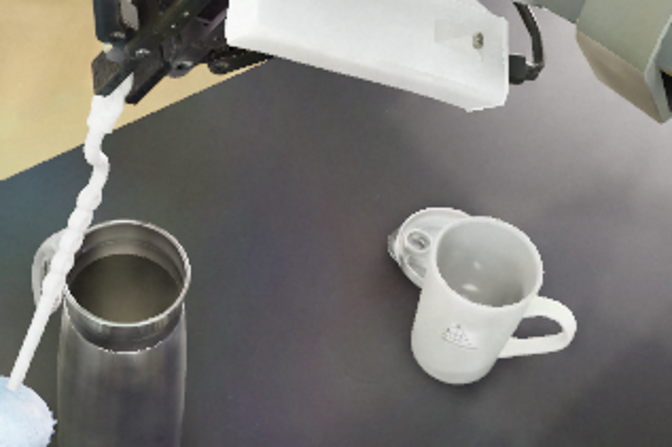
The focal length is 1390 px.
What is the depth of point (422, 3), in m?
0.557
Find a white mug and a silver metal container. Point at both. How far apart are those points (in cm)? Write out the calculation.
White mug: at (480, 318), depth ≈ 103.3 cm
Silver metal container: at (132, 331), depth ≈ 88.1 cm
Offset across the image ≈ 25.1 cm
Depth offset = 103.3 - 88.1 = 15.2 cm
Total distance = √(offset across the image² + depth offset²) = √(25.1² + 15.2²) = 29.3 cm
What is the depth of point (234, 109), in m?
1.295
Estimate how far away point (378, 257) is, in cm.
119.8
